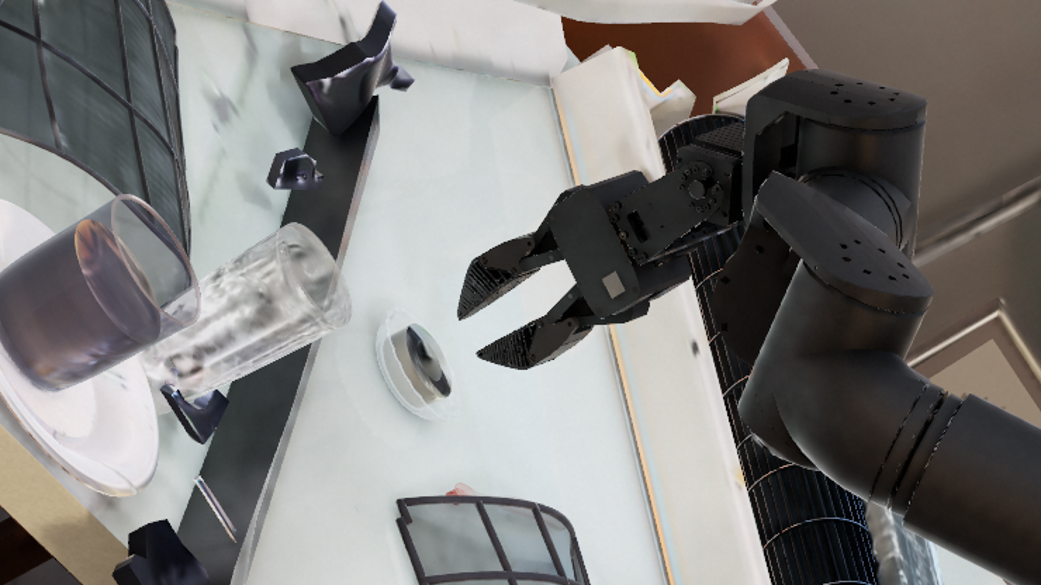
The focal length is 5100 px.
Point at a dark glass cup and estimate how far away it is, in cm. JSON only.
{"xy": [125, 298], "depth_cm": 281.3}
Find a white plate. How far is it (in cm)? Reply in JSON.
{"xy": [121, 414], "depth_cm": 292.4}
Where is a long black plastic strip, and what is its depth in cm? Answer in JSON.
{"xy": [203, 580], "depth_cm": 284.0}
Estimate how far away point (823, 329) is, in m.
2.854
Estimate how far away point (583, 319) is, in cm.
328.0
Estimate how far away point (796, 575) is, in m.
3.630
